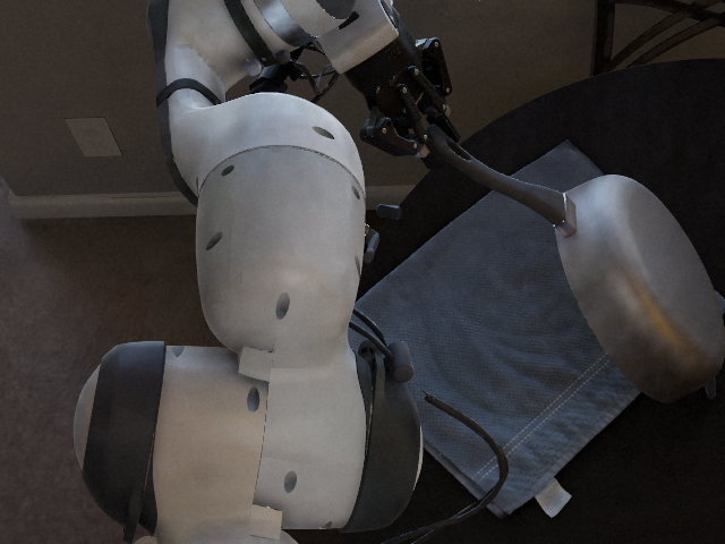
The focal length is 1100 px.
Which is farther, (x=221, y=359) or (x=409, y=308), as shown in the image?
(x=409, y=308)

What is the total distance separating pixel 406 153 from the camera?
106.8 cm

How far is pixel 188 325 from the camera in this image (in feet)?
7.550

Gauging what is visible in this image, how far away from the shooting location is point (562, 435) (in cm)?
134.4

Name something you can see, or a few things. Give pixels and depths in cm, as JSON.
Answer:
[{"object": "pan", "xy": [656, 261], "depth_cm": 117.6}, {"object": "chair", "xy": [599, 57], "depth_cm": 170.1}]

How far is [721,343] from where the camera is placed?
1220 mm

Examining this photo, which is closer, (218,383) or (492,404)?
(218,383)

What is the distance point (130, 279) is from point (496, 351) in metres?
1.177

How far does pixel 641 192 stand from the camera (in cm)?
124.6

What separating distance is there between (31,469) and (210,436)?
1670 millimetres

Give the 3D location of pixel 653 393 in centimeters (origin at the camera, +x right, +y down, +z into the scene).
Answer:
(31.1, 13.0, 117.5)

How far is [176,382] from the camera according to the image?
2.138 ft

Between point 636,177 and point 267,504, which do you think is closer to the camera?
point 267,504

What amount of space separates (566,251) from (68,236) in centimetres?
154.1

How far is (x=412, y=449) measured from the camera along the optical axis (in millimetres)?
678

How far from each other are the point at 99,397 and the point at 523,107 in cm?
107.0

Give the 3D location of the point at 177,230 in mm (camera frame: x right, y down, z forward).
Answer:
(-408, -91, 2414)

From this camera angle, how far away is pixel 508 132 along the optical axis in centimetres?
157.4
